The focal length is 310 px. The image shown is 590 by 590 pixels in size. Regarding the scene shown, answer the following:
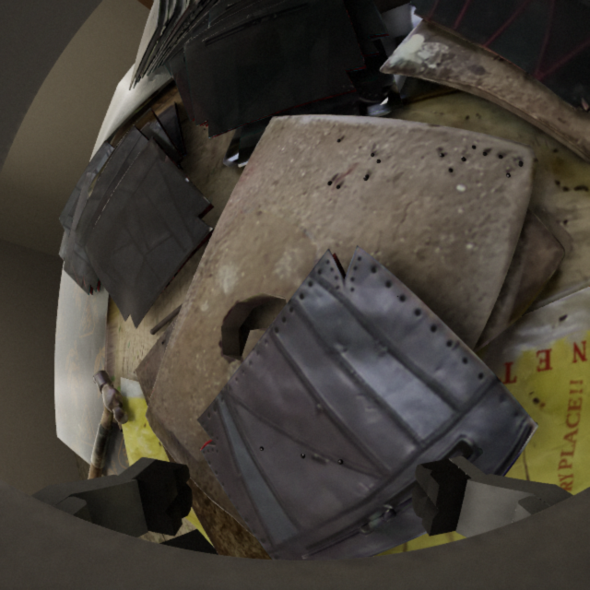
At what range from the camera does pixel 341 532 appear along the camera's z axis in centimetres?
14.2

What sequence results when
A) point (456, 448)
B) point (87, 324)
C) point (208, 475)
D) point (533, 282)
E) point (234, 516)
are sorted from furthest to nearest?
point (87, 324) > point (208, 475) > point (234, 516) > point (533, 282) > point (456, 448)

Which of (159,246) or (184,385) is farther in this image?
(159,246)

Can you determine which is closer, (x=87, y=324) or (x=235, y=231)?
(x=235, y=231)

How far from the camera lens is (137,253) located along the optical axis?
33.4cm

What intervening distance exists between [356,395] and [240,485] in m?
0.117

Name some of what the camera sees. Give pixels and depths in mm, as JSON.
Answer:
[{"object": "hammer", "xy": [115, 397], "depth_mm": 349}]

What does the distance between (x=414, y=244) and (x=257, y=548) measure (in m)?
0.289

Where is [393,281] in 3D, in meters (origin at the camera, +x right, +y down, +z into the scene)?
(0.052, -0.007, 0.157)

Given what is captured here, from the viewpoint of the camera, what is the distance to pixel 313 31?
22.9 centimetres

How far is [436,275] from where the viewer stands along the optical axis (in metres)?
0.170

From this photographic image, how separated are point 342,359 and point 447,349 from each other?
0.059 metres

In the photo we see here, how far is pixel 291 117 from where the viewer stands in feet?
0.847

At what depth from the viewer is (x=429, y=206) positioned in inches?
7.07

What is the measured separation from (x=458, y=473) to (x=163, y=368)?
0.284 metres

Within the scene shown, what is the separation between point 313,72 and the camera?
0.249 meters

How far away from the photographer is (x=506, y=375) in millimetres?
163

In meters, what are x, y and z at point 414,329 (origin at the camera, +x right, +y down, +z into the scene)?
(0.061, 0.018, 0.147)
